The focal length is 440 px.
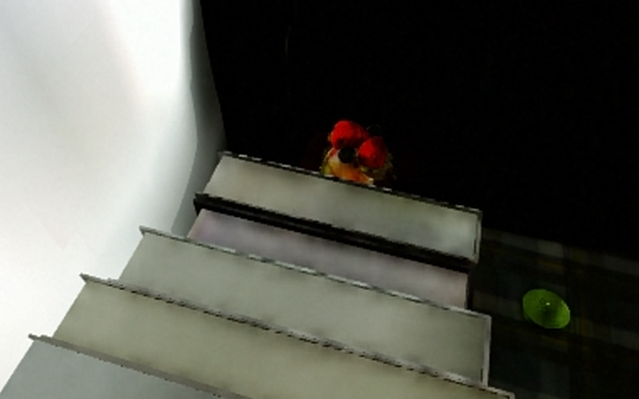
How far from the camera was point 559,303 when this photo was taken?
1.461 ft

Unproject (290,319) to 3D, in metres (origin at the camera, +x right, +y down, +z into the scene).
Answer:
(-0.013, 0.050, 0.179)

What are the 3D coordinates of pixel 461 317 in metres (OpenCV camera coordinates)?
(0.060, 0.050, 0.183)

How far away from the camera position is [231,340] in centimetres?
17.2

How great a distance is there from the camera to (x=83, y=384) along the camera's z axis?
0.515 feet

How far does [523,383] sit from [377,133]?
266 mm

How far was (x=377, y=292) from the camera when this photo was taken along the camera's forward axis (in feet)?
0.62

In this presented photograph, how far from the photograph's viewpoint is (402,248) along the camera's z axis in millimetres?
232

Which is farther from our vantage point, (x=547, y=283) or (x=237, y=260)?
(x=547, y=283)

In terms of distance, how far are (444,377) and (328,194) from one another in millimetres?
120

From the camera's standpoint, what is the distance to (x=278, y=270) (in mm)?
193

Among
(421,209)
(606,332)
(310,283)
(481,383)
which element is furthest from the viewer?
(606,332)

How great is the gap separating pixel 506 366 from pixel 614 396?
0.314ft

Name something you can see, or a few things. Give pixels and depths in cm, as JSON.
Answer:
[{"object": "lime green round disc", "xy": [554, 319], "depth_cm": 43.4}, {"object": "grey book", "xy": [444, 223], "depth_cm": 24.3}]

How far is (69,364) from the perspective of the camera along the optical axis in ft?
0.53

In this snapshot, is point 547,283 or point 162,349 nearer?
point 162,349

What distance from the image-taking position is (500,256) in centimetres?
48.5

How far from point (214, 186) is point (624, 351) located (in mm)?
425
